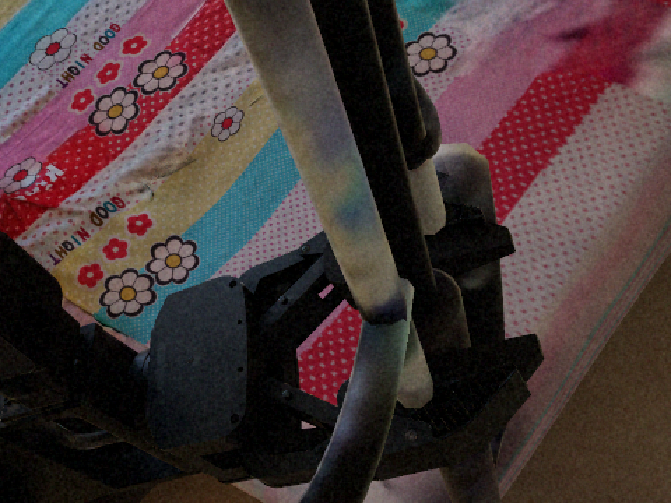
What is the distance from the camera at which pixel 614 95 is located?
3.825 feet

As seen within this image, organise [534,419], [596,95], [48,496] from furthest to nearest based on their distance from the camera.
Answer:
1. [596,95]
2. [534,419]
3. [48,496]

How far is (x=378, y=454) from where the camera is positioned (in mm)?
240

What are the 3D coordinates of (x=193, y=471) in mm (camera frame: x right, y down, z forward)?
(-73, 113, 420)

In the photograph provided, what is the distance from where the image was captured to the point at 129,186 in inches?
51.16

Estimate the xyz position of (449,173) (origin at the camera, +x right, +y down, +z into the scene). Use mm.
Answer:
(55, -38, 392)

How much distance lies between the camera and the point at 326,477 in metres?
0.226

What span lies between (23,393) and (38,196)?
3.463 ft

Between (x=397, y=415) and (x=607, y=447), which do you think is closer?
(x=397, y=415)

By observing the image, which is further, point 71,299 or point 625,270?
point 71,299

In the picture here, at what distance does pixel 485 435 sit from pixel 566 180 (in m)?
0.861

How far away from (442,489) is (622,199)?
458 mm

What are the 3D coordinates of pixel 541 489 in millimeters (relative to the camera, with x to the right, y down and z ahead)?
(382, 442, 1499)

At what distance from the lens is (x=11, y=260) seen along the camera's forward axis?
319 millimetres

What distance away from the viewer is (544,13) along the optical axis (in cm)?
125.8

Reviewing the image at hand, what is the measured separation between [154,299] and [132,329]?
54mm

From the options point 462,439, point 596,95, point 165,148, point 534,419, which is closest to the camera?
point 462,439

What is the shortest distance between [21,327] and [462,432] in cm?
17.3

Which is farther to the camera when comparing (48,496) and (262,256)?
(262,256)

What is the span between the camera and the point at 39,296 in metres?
0.331

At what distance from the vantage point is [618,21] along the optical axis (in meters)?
1.219

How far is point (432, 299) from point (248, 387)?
0.089 m

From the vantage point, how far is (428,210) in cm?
32.0
